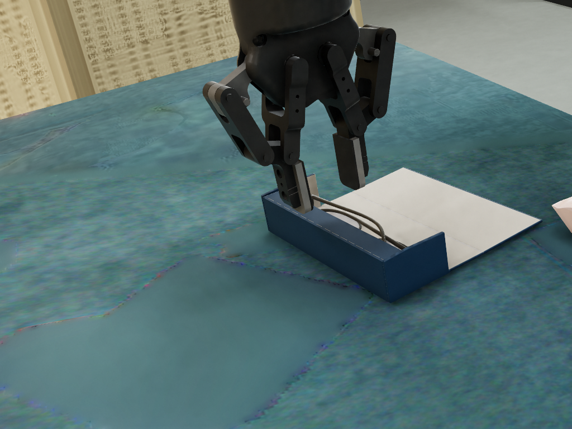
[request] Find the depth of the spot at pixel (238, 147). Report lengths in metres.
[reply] 0.553 meters
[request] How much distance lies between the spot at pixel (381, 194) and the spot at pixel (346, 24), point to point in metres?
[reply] 0.176 meters
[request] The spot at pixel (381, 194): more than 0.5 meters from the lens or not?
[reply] yes
